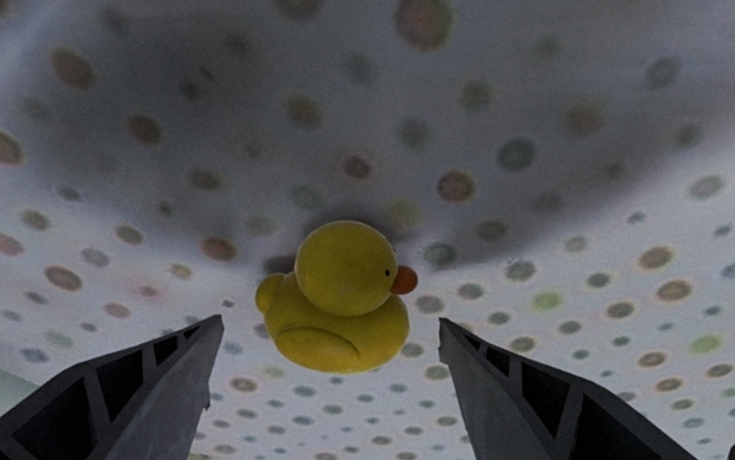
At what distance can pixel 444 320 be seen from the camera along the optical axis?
0.117 m

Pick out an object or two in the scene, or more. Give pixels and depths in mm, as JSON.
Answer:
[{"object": "yellow duck figurine", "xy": [340, 274], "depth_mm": 106}]

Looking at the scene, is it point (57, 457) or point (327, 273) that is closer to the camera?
point (57, 457)

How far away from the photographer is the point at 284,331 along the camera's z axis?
0.114 metres

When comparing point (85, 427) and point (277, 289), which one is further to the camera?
point (277, 289)

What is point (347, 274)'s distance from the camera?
0.106m

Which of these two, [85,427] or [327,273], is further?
[327,273]

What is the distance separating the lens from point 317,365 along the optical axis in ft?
0.374

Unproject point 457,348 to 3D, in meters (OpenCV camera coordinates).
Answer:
(0.017, 0.024, 0.105)

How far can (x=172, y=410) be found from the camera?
3.27 inches

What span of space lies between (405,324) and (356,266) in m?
0.023

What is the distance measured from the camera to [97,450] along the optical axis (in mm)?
62

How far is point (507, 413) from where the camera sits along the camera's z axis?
80 millimetres

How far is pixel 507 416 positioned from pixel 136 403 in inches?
2.20

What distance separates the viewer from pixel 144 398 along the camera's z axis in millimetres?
72

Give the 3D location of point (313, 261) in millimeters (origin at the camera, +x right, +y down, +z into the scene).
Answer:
(-13, 7, 108)

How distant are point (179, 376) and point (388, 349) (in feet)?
0.159
